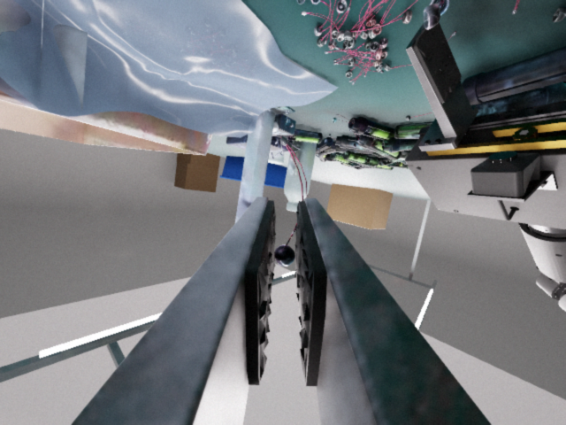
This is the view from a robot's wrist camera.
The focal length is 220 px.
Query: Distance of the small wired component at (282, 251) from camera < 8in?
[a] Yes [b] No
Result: [a]
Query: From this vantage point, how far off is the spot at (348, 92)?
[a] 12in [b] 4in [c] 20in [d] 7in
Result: [a]
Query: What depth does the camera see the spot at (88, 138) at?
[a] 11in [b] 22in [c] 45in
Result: [b]
